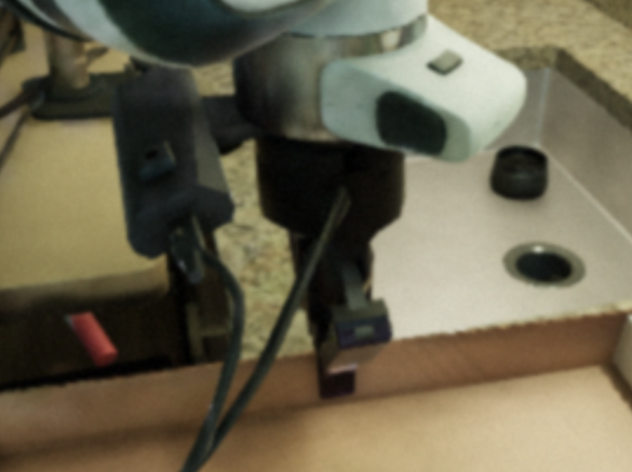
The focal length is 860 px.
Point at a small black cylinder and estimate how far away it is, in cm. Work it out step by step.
Location: (518, 177)
Edges: (489, 173), (546, 173)
Apparent size = 546 − 489 = 57 px
Real size ≈ 6.8 cm
Depth = focal length × real size ÷ apparent size = 860 × 6.8 ÷ 57 = 102.6 cm
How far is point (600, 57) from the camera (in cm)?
103.8
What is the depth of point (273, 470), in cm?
46.8
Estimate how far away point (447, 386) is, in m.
0.525
